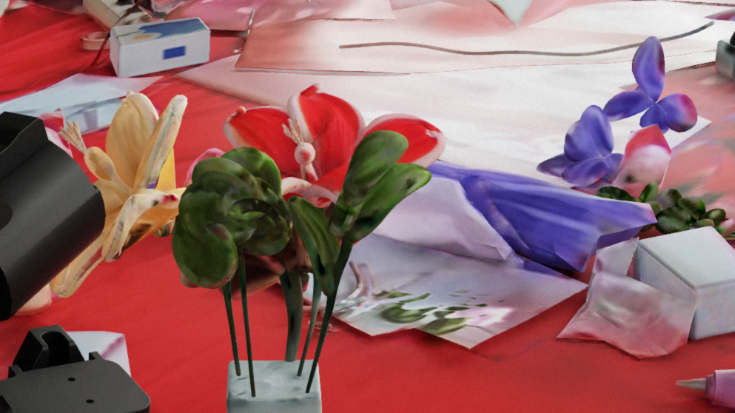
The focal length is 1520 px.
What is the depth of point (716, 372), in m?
0.96
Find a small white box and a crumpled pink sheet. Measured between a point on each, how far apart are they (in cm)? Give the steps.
Small white box: at (147, 52), depth ~ 168.0 cm
Crumpled pink sheet: at (641, 322), depth ~ 103.4 cm
Gap across the image ~ 44.6 cm
Depth gap = 168.0 - 103.4 = 64.6 cm
Straight-line distance = sqrt(gap across the image**2 + depth gap**2) = sqrt(44.6**2 + 64.6**2) = 78.5 cm
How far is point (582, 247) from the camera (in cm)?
112.6
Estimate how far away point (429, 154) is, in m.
0.82
